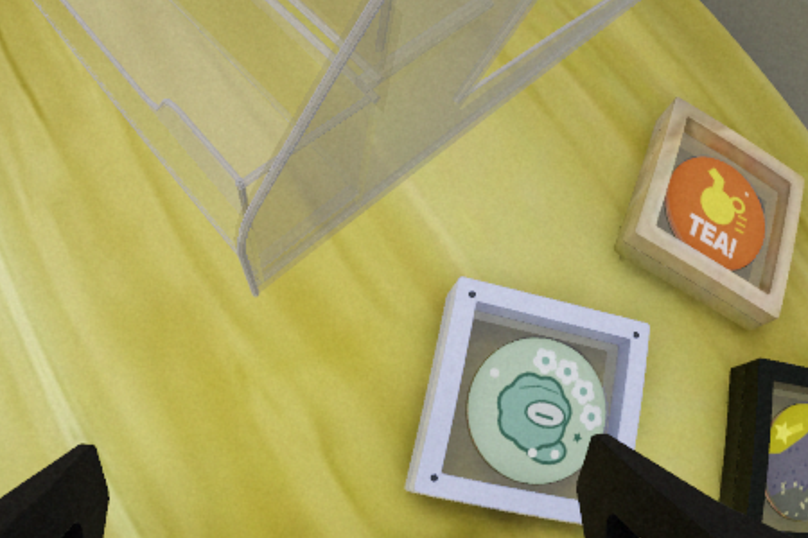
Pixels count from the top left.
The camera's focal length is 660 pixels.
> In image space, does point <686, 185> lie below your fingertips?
no
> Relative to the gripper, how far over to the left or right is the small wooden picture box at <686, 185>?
0.132 metres right
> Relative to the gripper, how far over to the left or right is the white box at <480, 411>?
0.044 metres right
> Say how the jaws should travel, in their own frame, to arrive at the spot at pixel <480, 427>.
0.044 metres right; 0.048 metres down; 0.067 metres forward
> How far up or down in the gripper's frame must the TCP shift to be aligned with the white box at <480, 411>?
0.045 metres down
